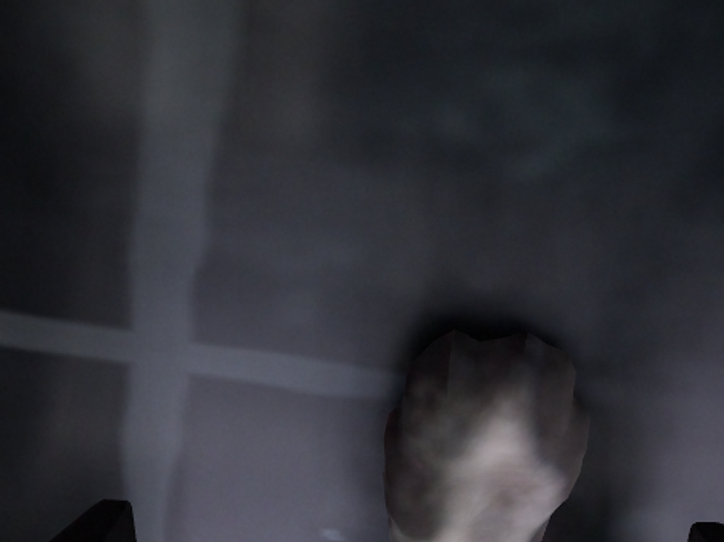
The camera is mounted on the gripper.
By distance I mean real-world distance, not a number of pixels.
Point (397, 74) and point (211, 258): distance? ~3.5 centimetres
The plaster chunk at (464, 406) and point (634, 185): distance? ~3.4 centimetres
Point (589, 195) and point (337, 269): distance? ~3.0 centimetres
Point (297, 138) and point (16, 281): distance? ~4.3 centimetres
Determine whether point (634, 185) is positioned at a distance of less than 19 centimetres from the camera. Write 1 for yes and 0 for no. 1
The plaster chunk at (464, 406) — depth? 13.2 centimetres or so.
